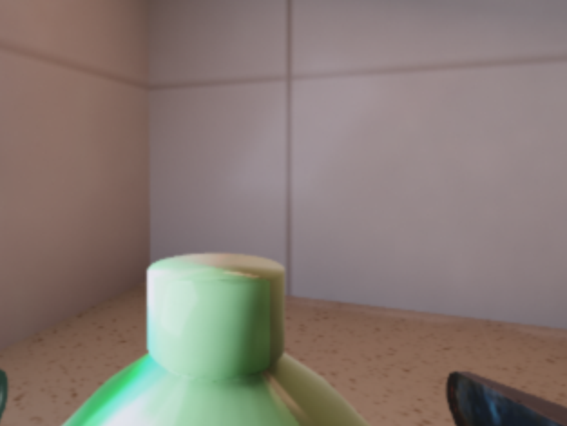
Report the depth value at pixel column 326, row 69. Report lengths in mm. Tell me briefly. In camera coordinates, pixel column 326, row 69 has a depth of 785 mm.
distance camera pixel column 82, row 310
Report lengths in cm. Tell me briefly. Pixel column 82, row 310 lies at roughly 71.3 cm from the camera.
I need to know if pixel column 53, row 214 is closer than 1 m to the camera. yes
